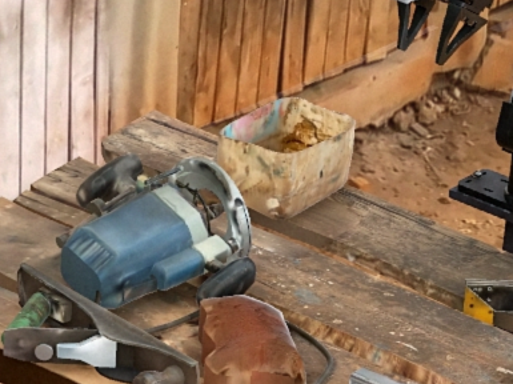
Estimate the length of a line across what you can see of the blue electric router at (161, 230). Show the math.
Real size ≈ 23.6 cm
Opposite edges: (66, 232), (251, 229)
Size in the image = √((251 - 66)² + (232 - 229)²) = 185 px
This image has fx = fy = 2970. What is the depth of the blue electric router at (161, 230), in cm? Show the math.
Depth = focal length · real size / size in the image = 2970 · 23.6 / 185 = 378.9 cm
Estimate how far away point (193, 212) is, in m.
3.75
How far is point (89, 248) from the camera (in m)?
3.71
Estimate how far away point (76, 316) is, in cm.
366.3
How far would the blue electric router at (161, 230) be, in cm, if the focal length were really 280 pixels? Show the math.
Depth = focal length · real size / size in the image = 280 · 23.6 / 185 = 35.7 cm
